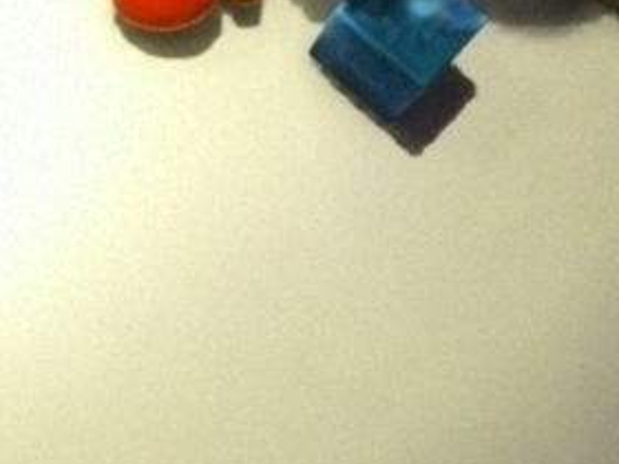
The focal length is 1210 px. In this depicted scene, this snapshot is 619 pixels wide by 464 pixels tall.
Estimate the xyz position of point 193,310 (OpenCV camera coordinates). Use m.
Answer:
(-0.054, 0.037, 0.567)

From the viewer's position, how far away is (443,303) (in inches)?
23.75

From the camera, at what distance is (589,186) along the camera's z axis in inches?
25.26

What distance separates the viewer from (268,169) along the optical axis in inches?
23.44

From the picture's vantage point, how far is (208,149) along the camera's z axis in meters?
0.589

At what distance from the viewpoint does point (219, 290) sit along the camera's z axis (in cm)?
57.3

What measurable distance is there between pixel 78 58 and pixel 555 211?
0.828 ft

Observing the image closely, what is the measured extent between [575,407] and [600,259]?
7.6 cm

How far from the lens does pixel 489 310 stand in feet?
1.998

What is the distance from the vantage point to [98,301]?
55.6 cm

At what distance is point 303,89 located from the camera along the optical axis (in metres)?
0.612

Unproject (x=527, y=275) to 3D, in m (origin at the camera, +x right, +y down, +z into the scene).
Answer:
(0.106, 0.020, 0.619)

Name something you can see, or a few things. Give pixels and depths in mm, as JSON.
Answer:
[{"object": "blue block", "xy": [387, 54], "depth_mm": 567}]
